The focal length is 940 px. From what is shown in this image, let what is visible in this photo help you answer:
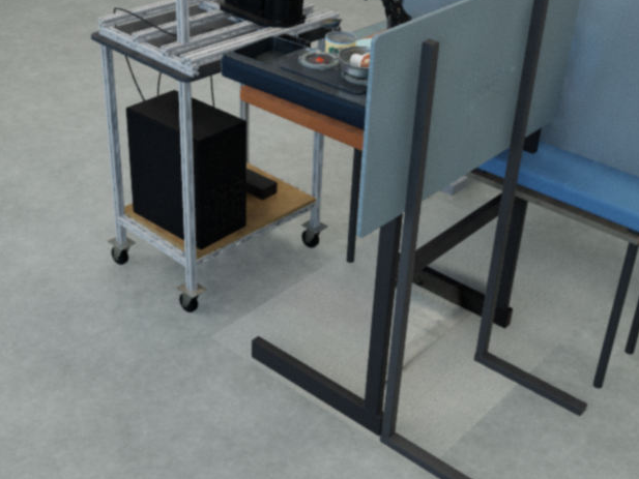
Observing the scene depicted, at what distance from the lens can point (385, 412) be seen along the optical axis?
196.9 centimetres

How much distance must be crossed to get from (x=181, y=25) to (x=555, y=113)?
84.4 centimetres

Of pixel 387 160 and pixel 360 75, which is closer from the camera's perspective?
pixel 387 160

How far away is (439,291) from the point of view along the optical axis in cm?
246.5

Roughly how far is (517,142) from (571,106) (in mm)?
254

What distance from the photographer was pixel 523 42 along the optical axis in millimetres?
1819

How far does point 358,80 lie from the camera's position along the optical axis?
1778 millimetres

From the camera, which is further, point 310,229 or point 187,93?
point 310,229

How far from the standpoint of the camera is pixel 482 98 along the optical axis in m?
1.775

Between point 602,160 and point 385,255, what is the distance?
615 millimetres

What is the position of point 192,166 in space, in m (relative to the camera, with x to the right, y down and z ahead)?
(-0.292, -0.168, 2.137)

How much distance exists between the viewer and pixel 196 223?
2.263 m

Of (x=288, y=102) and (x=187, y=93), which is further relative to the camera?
(x=187, y=93)

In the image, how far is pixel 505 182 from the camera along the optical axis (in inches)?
78.44

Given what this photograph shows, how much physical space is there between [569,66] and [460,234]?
0.463m

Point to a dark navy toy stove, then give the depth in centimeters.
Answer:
(311, 78), 179.9 centimeters

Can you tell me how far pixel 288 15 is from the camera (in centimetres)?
214.2

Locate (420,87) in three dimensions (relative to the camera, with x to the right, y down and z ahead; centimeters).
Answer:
(17.1, -25.6, 157.1)
